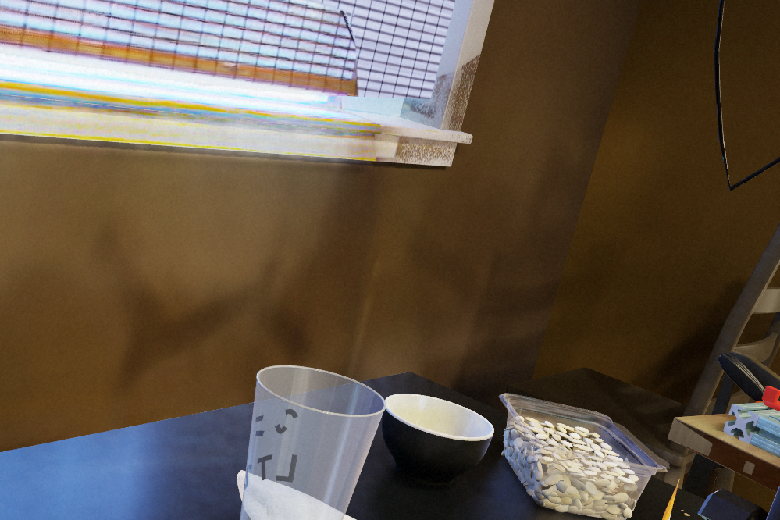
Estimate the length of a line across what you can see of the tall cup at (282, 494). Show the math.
Physical size ≈ 7.4 cm
Edges: (243, 490), (348, 503)
Size in the image = sqrt((348 - 243)^2 + (503 - 490)^2) = 106 px
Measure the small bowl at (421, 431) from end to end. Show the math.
Physical size ≈ 10.3 cm
Edges: (381, 427), (483, 456)
Size in the image = sqrt((483 - 381)^2 + (456 - 427)^2) = 106 px
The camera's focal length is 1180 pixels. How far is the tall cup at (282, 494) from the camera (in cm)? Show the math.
Depth = focal length * physical size / size in the image = 1180 * 7.4 / 106 = 82.4 cm
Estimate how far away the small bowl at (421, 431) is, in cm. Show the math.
Depth = focal length * physical size / size in the image = 1180 * 10.3 / 106 = 114.7 cm
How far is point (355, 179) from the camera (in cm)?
237.6
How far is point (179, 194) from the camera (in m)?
1.99
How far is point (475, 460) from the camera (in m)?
1.16
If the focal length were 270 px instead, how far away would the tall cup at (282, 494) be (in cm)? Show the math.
Depth = focal length * physical size / size in the image = 270 * 7.4 / 106 = 18.8 cm
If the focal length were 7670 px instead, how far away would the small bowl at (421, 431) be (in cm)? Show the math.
Depth = focal length * physical size / size in the image = 7670 * 10.3 / 106 = 745.3 cm
